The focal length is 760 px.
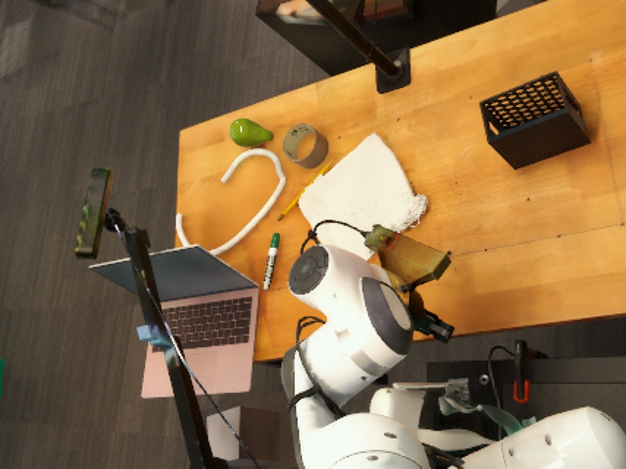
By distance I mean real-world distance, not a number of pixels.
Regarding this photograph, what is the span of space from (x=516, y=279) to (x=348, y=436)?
65.9 centimetres

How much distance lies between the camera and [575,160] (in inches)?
51.33

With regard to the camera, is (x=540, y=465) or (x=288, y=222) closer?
(x=540, y=465)

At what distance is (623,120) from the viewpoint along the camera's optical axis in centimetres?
127.6

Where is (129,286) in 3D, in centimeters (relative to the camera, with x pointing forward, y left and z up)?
(167.1, 40.3, -11.4)

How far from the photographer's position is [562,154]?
4.330 ft

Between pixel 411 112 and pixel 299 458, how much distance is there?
0.872 meters

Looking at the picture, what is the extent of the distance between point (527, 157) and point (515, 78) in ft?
0.591

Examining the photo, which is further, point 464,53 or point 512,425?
point 464,53

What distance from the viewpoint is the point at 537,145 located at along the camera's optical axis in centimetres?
128.2

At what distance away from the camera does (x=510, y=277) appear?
4.303 ft

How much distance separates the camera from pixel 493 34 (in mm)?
1460

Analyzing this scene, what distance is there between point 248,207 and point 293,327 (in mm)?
311

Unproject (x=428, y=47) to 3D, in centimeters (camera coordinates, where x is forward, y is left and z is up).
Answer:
(153.6, -23.3, 37.6)

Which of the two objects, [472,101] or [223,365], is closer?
[472,101]

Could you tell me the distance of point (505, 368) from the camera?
1.385 meters

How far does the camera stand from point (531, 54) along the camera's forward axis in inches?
55.27
